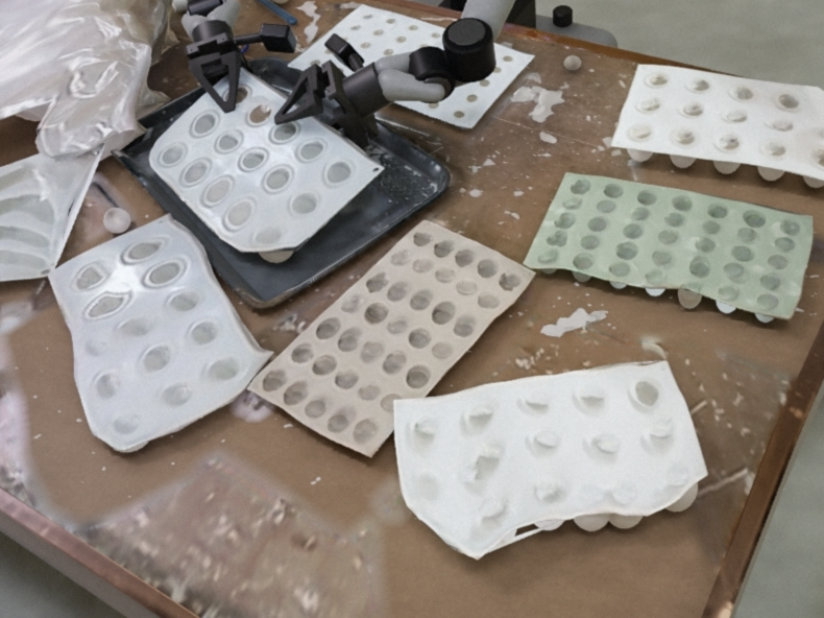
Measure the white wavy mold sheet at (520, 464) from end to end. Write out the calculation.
Actual size ≈ 29.1 cm
Edges: (400, 485), (696, 434)
Size in pixels = √((696 - 400)² + (485 - 434)²) = 300 px
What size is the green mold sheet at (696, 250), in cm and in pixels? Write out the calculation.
Actual size ≈ 31.3 cm
Edges: (542, 220), (806, 272)
Size in pixels = √((806 - 542)² + (272 - 220)²) = 269 px
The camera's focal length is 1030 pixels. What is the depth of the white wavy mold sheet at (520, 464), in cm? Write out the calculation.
Depth = focal length × actual size / size in pixels = 1030 × 29.1 / 300 = 99.9 cm
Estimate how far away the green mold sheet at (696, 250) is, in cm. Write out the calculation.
Depth = focal length × actual size / size in pixels = 1030 × 31.3 / 269 = 119.8 cm
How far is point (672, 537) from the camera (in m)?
0.984
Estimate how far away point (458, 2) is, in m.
1.945
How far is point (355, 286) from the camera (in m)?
1.200
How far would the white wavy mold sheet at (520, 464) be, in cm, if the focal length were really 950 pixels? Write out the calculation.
Depth = focal length × actual size / size in pixels = 950 × 29.1 / 300 = 92.2 cm
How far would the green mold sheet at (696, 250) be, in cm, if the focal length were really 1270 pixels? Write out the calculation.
Depth = focal length × actual size / size in pixels = 1270 × 31.3 / 269 = 147.8 cm
